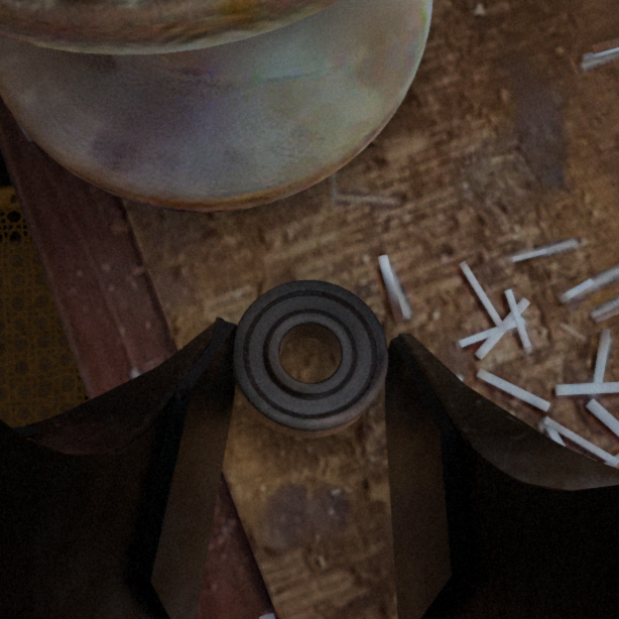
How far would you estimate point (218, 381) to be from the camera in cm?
12.1

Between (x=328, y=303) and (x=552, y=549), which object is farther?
(x=328, y=303)

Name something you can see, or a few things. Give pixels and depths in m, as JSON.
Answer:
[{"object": "ball bearing", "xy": [258, 334], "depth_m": 0.147}]

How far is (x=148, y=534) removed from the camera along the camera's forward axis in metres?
0.083

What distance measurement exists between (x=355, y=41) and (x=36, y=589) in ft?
0.520

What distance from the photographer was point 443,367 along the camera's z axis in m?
0.119

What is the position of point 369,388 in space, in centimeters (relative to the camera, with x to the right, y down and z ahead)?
(1.3, 1.8, 14.4)

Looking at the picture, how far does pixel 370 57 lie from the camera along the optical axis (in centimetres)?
17.3

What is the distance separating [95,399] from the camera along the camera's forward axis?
0.092 m

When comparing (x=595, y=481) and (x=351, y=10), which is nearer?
(x=595, y=481)

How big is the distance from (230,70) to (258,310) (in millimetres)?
62

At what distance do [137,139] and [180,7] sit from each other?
0.085m

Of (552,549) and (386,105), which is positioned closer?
(552,549)

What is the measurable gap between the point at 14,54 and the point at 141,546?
0.476 ft

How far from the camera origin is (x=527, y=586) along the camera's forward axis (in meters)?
0.062

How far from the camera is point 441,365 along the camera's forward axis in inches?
4.74

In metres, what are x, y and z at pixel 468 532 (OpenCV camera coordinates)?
(0.021, 0.029, 0.083)

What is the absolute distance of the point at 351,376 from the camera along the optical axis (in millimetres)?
145
